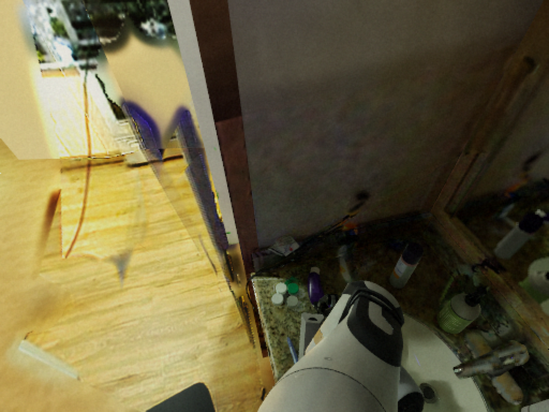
Input: The spot at pixel (483,162) is how far from the camera?
Output: 66.0 centimetres
Input: Of the tall bottle at (403,269) and the faucet at (516,347), is the latter farther from the camera?
Output: no
Input: Could you estimate how much farther the spot at pixel (528,274) is from the camera than the spot at pixel (270,120)?
Output: 10.8 centimetres
Input: Need the farther of the spot at pixel (411,390) and the soap pump bottle at (450,319) from the camera.
Output: the soap pump bottle at (450,319)
Input: Need depth of the spot at pixel (309,44) from the camera.
Output: 44.2 centimetres
Input: What is the distance between the faucet at (516,347) and the soap pump bottle at (450,319), measured point to point?
Output: 14.0 centimetres
